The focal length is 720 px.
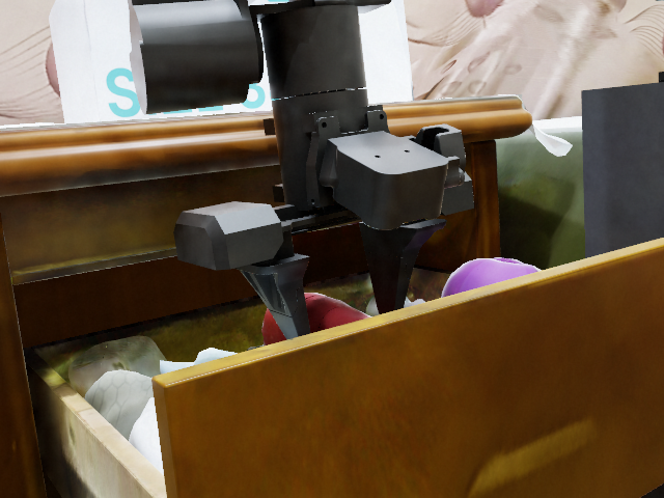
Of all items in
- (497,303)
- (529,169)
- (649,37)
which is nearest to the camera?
(497,303)

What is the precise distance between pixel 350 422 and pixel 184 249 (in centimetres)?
15.5

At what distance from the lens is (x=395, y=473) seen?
1.023 feet

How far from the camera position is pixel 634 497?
42.0 centimetres

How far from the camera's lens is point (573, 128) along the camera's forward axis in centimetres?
70.1

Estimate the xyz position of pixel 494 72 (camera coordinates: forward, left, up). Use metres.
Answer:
(1.060, -0.240, 0.261)

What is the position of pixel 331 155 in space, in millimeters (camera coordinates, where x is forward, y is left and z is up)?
(386, 0, 51)

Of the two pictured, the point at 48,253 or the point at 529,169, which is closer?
the point at 48,253

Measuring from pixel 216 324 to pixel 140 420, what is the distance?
24.9 centimetres

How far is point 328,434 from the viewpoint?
11.38 inches

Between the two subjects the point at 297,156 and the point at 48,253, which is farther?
the point at 48,253

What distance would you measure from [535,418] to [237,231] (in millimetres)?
179

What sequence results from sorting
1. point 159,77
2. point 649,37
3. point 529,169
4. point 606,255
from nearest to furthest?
1. point 159,77
2. point 606,255
3. point 529,169
4. point 649,37

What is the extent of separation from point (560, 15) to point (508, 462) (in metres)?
0.921

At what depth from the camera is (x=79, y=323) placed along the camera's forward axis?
0.789 meters

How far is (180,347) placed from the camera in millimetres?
584

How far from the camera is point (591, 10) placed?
1.141 m

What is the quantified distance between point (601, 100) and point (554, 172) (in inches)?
7.10

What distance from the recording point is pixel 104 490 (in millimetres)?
362

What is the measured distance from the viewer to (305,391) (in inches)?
11.05

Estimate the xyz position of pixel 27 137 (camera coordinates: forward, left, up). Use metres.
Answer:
(0.404, 0.171, 0.063)

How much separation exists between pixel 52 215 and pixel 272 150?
5.74 inches

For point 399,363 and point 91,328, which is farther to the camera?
point 91,328
